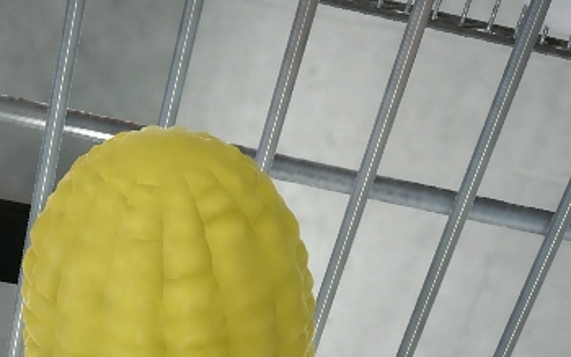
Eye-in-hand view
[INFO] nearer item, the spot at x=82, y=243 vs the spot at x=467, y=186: spot at x=82, y=243
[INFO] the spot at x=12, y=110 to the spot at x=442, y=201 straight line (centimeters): 8.5
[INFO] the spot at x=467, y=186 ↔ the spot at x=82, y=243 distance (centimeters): 12.9
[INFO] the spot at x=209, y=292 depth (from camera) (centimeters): 11.0
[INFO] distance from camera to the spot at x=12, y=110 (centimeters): 21.9
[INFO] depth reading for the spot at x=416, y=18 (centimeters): 21.1
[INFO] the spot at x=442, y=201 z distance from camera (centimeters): 23.2
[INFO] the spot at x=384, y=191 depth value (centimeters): 23.1
